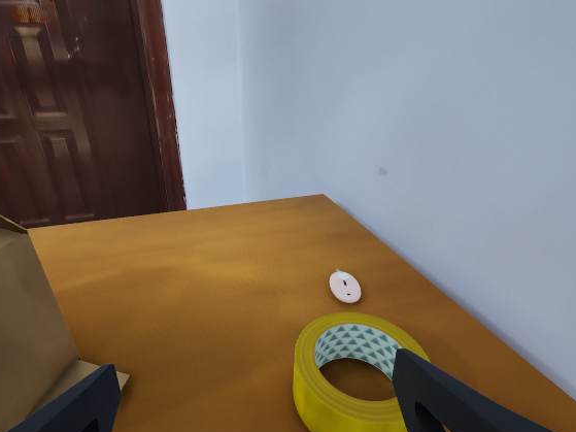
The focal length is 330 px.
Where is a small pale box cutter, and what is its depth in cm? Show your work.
Location: (346, 287)
Opposite edges: (329, 279), (360, 295)
Size in pixels = sqrt((360 - 329)^2 + (295 - 279)^2) = 35 px
Real size ≈ 4.2 cm
Distance from the camera = focal length * real size / size in pixels = 330 * 4.2 / 35 = 39.6 cm
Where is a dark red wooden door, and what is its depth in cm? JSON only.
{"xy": [173, 179], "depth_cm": 154.4}
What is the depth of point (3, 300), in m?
0.226
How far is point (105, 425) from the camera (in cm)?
9.6
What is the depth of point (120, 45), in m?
1.409
